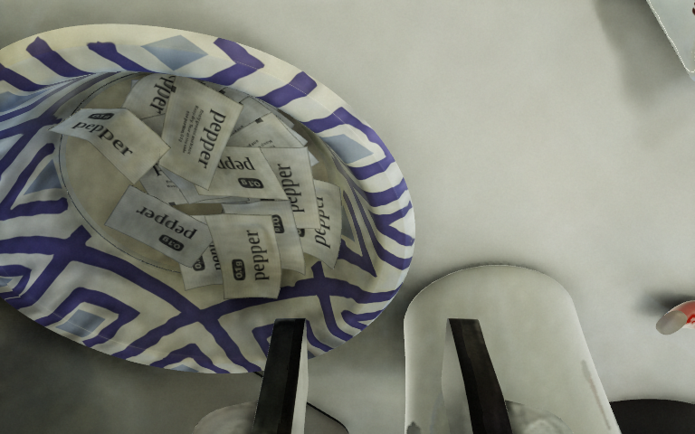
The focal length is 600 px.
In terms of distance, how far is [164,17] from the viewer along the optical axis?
0.178 meters

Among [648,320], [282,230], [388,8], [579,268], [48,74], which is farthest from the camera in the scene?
[648,320]

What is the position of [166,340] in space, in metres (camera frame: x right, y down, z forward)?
(-0.073, 0.050, 0.240)

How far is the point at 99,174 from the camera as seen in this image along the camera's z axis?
21.9 cm

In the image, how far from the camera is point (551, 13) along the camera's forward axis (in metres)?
0.174

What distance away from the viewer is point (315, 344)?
23.0 centimetres

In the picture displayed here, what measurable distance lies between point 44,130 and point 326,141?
0.322ft

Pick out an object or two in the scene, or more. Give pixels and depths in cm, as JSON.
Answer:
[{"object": "pepper packet", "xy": [246, 236], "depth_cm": 22.9}, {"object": "small shard", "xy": [680, 320], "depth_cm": 24.8}]

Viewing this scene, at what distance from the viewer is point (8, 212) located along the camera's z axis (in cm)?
20.0

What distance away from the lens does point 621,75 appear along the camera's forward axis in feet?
0.616

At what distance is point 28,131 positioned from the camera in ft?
0.614

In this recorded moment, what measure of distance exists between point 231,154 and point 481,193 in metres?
0.093

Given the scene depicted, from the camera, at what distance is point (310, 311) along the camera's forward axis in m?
0.233

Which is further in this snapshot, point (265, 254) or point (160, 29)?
point (265, 254)

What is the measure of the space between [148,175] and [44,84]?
0.210 ft

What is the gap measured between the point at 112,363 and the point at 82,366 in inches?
0.53

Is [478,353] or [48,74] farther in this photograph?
[48,74]

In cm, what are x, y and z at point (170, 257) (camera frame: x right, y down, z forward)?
(-7.2, 1.6, 24.2)
